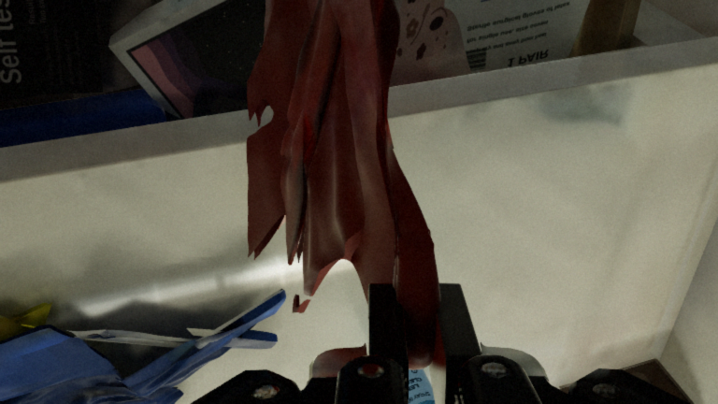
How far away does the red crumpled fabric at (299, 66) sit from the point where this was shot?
0.289 m

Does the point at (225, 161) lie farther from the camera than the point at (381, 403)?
yes

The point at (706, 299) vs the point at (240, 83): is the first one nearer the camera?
no

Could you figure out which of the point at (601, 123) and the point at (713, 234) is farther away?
the point at (713, 234)

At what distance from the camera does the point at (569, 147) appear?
0.520 m

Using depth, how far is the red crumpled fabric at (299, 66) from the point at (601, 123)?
0.303 m

